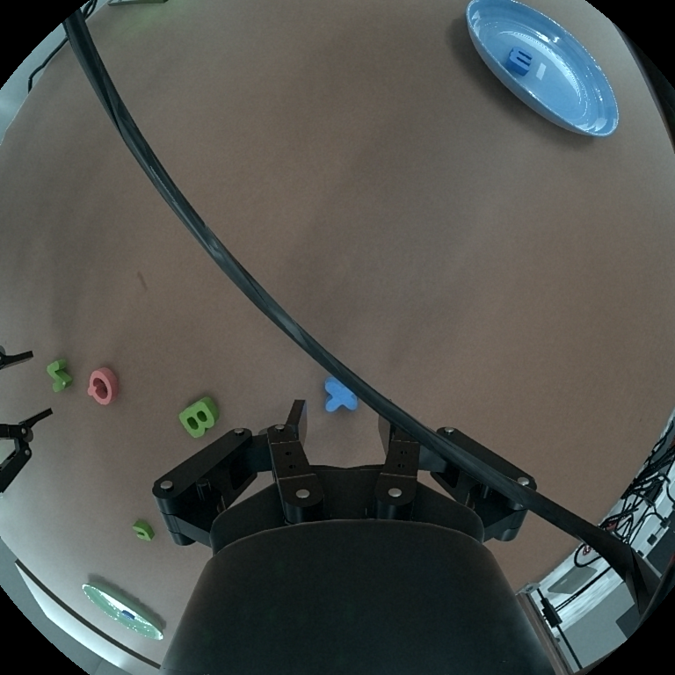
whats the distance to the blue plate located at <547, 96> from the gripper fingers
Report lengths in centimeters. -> 35.9 cm
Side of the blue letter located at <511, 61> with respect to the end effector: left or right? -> Right
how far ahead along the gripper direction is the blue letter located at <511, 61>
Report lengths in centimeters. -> 2.1 cm
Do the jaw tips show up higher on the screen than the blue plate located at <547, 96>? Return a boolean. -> False
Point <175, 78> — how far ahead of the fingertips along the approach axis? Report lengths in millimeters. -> 35 mm
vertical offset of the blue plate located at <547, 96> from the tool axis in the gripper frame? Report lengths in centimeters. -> Up: 29.0 cm
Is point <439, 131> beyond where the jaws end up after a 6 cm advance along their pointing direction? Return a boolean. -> False
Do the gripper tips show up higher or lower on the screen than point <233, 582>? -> Higher
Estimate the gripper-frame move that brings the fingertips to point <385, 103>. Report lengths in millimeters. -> Right: 35 mm / up: 232 mm / forward: 36 mm
